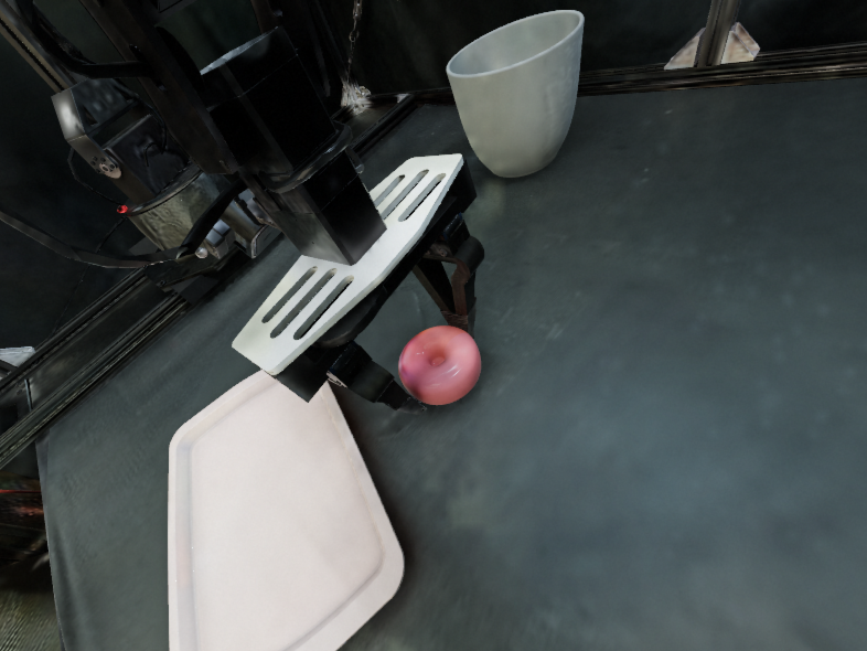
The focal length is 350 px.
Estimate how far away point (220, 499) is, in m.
0.269
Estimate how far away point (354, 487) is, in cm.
23.8
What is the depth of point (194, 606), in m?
0.226
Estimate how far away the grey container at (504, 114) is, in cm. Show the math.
True span ≈ 14.5 cm
Edge pixels: (508, 23), (550, 162)
Apparent span = sqrt((550 - 508)^2 + (162 - 23)^2) = 145 px
Distance = focal length * true span / apparent span = 350 * 14.5 / 145 = 35.0 cm
